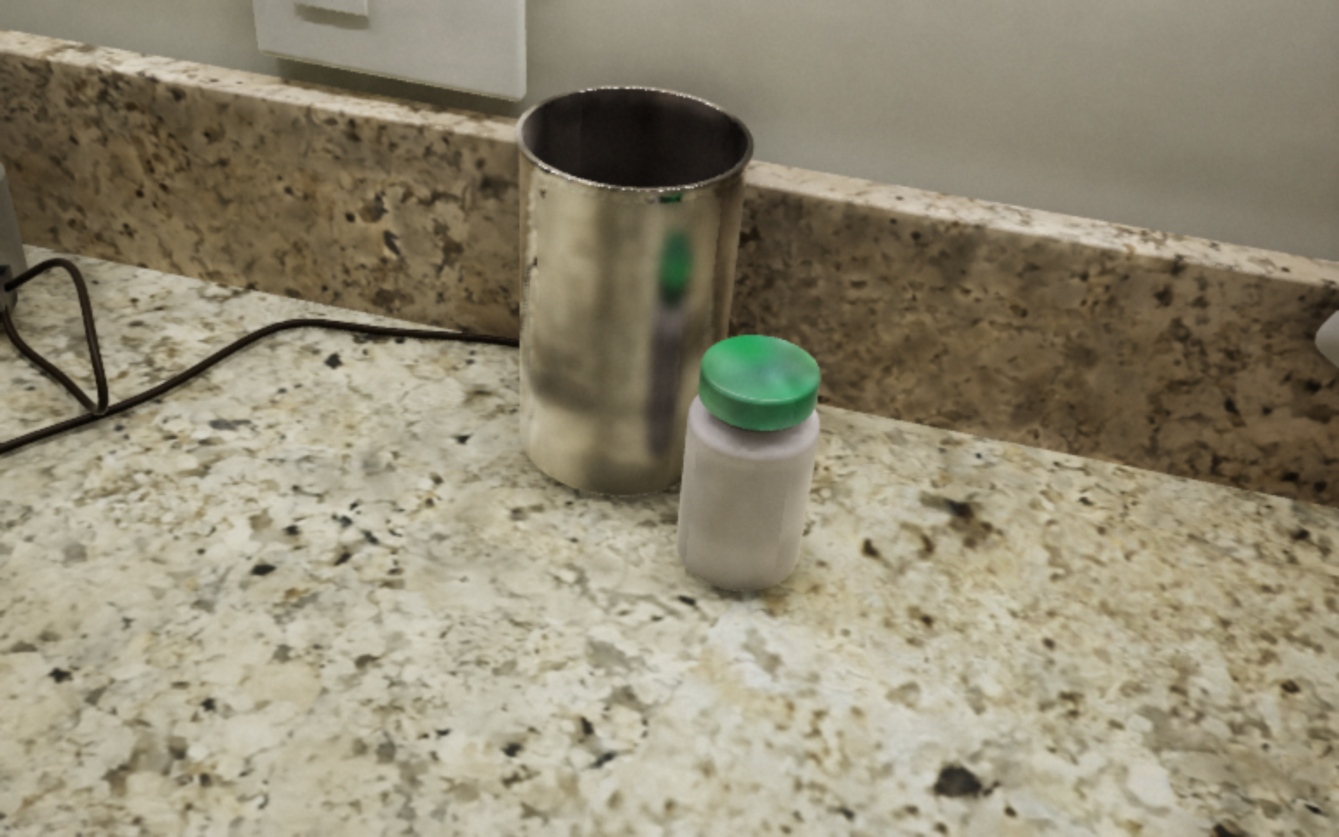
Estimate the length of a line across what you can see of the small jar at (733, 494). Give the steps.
Real span ≈ 4.6 cm
Edge pixels: (682, 488), (806, 504)
Span in the image = √((806 − 682)² + (504 − 488)²) = 125 px
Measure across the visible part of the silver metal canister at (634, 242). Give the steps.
Real span ≈ 16.1 cm
Edge pixels: (634, 85), (634, 494)
Span in the image = 494 − 85 = 409 px
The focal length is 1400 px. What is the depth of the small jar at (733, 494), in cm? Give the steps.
Depth = focal length × real span / span in the image = 1400 × 4.6 / 125 = 51.5 cm
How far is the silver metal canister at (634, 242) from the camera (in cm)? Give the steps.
Depth = focal length × real span / span in the image = 1400 × 16.1 / 409 = 55.1 cm
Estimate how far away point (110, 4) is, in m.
0.624
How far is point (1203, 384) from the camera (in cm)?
57.6
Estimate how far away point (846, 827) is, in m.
0.445
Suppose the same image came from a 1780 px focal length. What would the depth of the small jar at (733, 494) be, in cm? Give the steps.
Depth = focal length × real span / span in the image = 1780 × 4.6 / 125 = 65.5 cm
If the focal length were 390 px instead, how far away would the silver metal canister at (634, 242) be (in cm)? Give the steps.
Depth = focal length × real span / span in the image = 390 × 16.1 / 409 = 15.4 cm
